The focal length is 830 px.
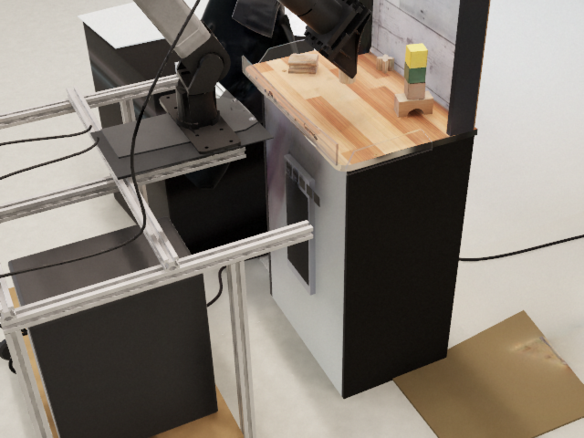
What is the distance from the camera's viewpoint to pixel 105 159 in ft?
4.190

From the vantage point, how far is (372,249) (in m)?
1.418

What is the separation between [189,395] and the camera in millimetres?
1314

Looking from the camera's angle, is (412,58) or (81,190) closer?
(81,190)

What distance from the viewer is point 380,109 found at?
143.1 centimetres

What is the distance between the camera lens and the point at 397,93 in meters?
1.476

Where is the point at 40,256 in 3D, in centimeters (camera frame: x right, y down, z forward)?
(-37.1, 5.6, 122.7)

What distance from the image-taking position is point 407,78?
137.5cm

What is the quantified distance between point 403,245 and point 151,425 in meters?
0.519

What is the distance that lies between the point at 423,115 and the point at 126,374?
0.646m

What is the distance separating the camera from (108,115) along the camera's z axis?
1971 millimetres

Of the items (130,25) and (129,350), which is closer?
(129,350)

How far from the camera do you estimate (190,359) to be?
1.271m

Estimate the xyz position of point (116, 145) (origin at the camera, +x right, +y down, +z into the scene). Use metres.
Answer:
(-0.269, -0.112, 1.270)

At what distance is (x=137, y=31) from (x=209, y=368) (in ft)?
2.842

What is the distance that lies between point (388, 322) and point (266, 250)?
18.95 inches

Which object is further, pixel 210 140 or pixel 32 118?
pixel 32 118
